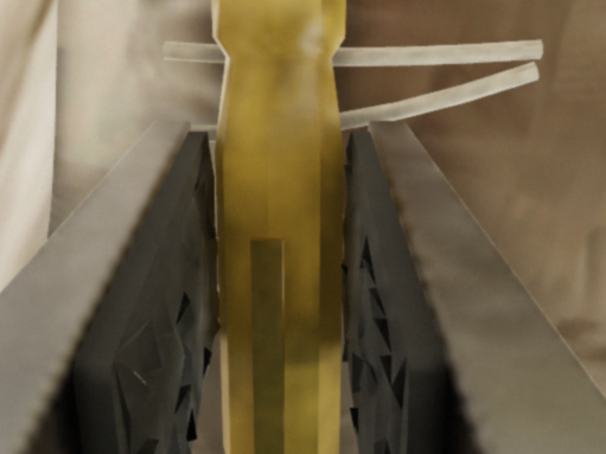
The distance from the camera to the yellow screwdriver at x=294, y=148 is 68 millimetres.
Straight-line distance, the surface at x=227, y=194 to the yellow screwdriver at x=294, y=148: 9 millimetres.
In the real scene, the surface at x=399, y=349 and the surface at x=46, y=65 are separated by 58 millimetres, point to point.
